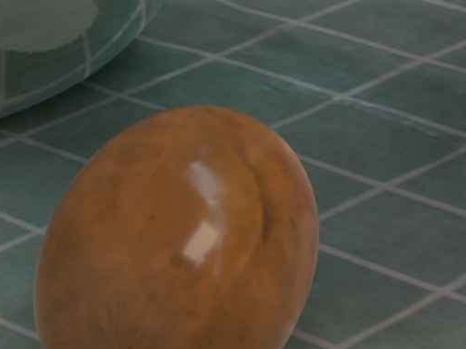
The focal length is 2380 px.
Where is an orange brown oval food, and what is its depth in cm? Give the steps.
Position in the image: (166, 241)
Endpoints: (57, 206), (294, 325)
Size in the image = √((294 - 57)² + (325 - 206)²) = 265 px
True size ≈ 5.4 cm
Depth = focal length · true size / size in the image = 2380 · 5.4 / 265 = 48.5 cm
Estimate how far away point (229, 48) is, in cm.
70.0
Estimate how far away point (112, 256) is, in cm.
46.5
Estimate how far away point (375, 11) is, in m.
0.726
